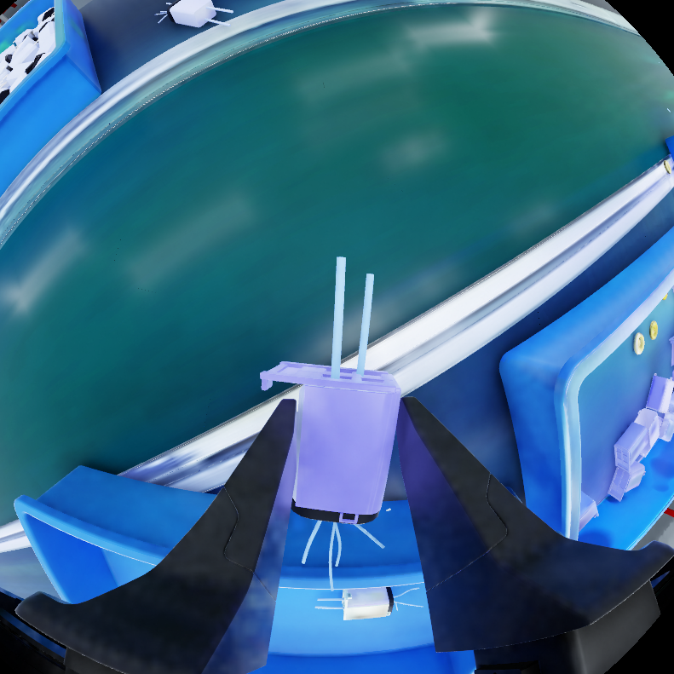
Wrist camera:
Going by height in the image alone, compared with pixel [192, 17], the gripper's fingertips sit lower.
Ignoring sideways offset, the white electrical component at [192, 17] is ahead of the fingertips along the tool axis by 23.7 centimetres.
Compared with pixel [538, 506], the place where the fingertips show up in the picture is higher.
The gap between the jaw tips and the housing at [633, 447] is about 35.9 centimetres.
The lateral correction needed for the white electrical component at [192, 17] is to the left.
